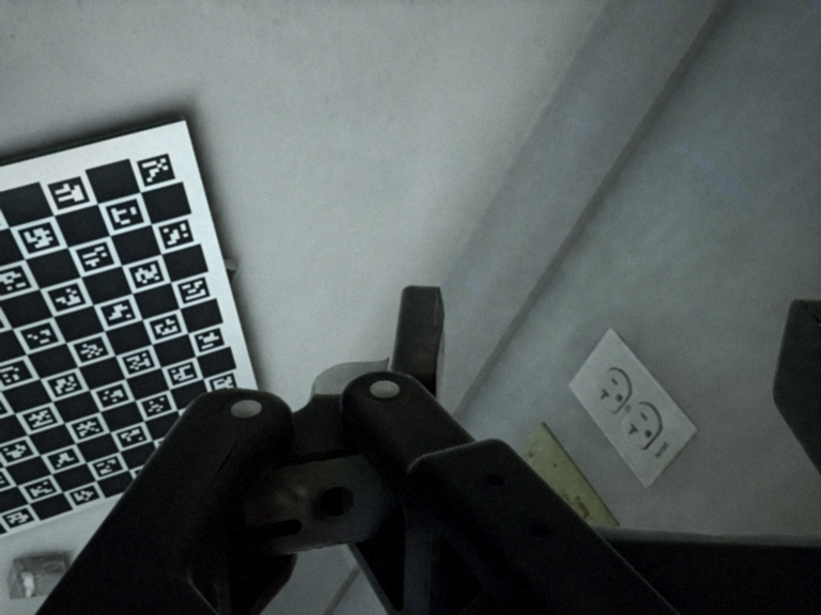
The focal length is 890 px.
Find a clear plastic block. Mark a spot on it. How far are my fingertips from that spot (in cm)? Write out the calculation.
Where the fingertips would meet: pixel (602, 325), depth ≈ 17.2 cm
Clear plastic block: pixel (36, 568), depth ≈ 86.4 cm
Ahead = object depth − fingertip depth = 86.4 − 17.2 = 69.2 cm
Right of the fingertips ≈ -40.1 cm
Down from the fingertips ≈ 25.1 cm
Total distance = √(ahead² + right² + down²) = √(69.2² + (-40.1)² + 25.1²) = 83.8 cm
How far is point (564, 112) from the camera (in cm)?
75.4
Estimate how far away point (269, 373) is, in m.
0.85
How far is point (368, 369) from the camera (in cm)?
13.7
